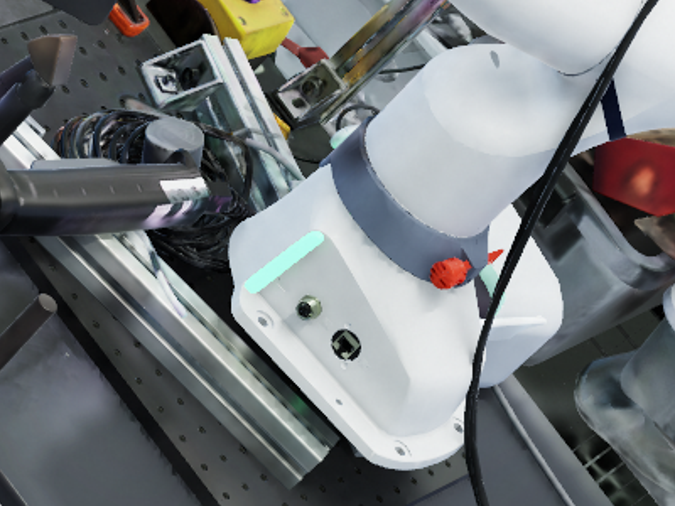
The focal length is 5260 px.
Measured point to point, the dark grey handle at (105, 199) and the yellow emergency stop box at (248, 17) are 0.37 meters apart.
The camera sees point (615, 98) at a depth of 3.60 meters.
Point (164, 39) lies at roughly 4.03 meters from the camera.
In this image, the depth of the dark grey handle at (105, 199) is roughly 3.68 meters.
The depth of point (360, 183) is 3.67 meters.
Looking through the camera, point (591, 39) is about 3.56 meters away.
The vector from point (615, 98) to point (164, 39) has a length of 0.53 meters.
